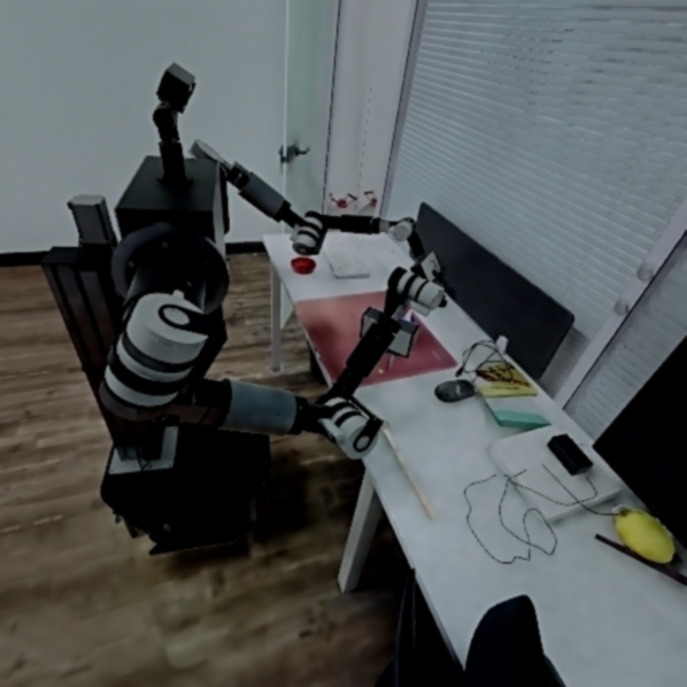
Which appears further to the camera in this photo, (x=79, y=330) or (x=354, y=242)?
(x=354, y=242)

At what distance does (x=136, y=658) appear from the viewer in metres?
1.156

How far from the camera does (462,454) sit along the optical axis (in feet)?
3.081

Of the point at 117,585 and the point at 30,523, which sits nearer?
the point at 117,585

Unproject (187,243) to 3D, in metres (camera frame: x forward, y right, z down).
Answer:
(0.702, -0.279, -0.179)

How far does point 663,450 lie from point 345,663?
3.563 ft

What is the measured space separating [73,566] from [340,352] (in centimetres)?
116.1

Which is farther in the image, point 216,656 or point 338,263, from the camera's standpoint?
point 338,263

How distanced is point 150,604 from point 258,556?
354 millimetres

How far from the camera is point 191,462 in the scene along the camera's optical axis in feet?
4.330

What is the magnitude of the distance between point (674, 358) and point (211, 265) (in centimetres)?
85.7

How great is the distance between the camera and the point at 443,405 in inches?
41.58

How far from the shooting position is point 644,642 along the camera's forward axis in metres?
0.675

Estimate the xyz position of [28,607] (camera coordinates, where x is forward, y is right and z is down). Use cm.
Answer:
(122.0, -97.7, 81.9)

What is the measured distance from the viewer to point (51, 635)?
1174mm

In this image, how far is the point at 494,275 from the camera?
1.246 metres

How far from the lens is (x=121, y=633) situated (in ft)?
3.922
